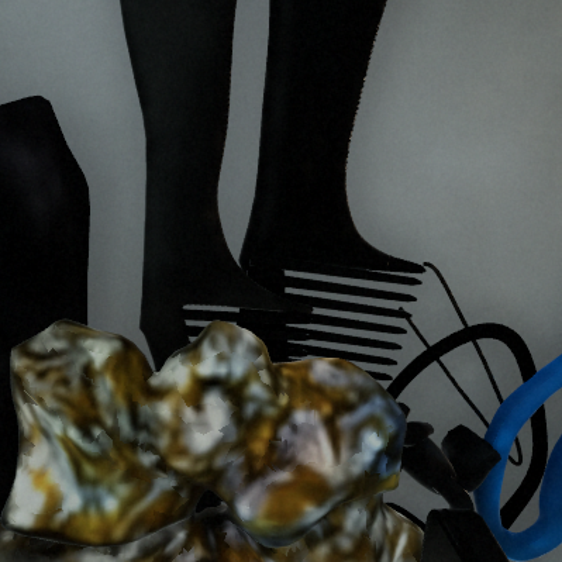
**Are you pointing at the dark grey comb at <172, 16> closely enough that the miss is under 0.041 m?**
No

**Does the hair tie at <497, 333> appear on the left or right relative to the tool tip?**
Right

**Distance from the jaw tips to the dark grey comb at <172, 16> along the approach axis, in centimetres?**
5.9 cm

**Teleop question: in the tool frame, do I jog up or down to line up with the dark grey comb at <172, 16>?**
Up

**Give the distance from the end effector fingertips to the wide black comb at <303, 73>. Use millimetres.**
92 mm

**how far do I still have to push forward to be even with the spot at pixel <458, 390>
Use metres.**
0.050 m

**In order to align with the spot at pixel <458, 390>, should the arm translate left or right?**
Right

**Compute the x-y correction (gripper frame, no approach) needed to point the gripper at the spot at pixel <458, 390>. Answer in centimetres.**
Right by 7.7 cm, down by 1.3 cm

